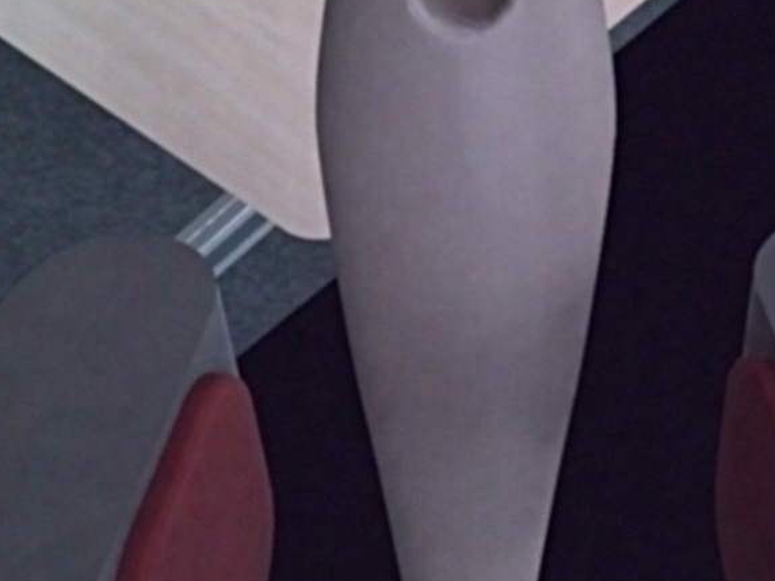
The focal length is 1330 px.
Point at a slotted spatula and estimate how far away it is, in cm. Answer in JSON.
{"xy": [474, 149], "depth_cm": 11.2}
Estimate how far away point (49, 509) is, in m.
0.102
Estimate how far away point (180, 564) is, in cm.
10.7
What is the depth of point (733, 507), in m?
0.125
